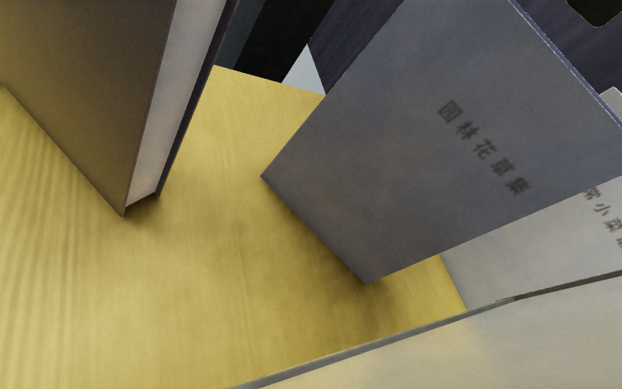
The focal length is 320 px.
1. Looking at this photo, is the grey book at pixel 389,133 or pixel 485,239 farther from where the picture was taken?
pixel 485,239
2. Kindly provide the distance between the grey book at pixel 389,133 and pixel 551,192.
11.4 centimetres
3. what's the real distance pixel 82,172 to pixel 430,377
27.9 centimetres
